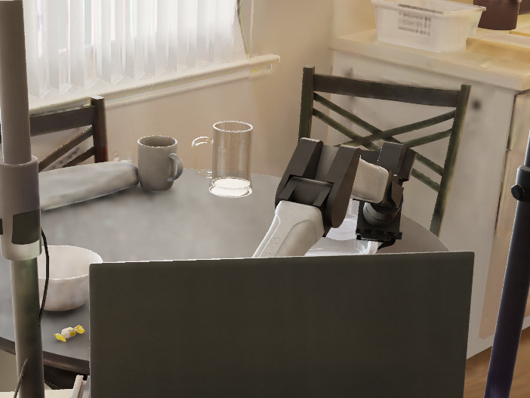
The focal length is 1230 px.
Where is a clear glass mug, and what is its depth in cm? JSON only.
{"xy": [235, 149], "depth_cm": 271.7}
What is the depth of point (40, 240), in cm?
133.5
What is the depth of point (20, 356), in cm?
138.2
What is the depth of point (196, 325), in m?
1.251
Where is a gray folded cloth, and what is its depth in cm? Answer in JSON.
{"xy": [69, 184], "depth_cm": 272.4}
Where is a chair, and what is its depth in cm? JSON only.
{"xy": [457, 97], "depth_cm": 324.6}
